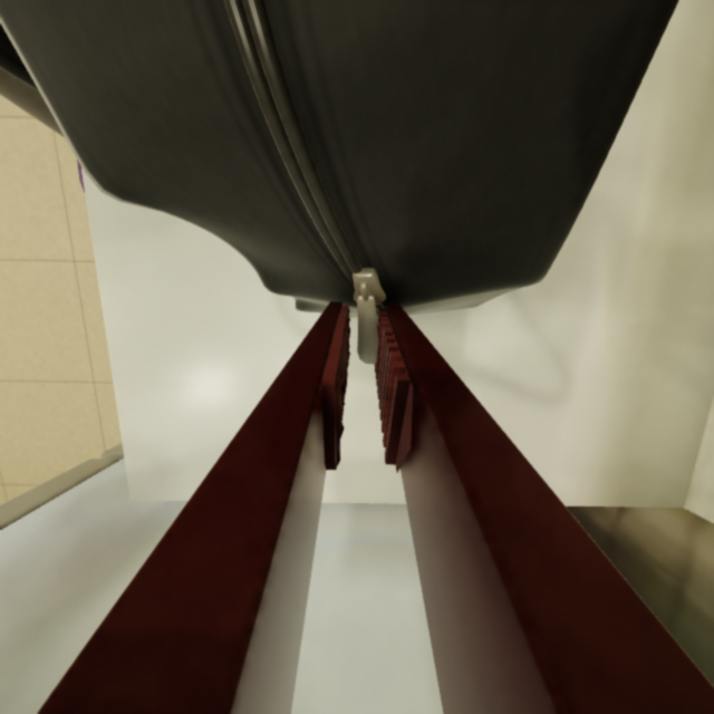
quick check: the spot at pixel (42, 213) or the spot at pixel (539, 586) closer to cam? The spot at pixel (539, 586).
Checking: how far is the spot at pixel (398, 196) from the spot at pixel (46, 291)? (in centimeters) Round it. About 188 cm.
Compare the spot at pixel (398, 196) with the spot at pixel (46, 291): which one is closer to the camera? The spot at pixel (398, 196).
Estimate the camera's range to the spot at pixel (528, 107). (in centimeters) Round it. About 3 cm.
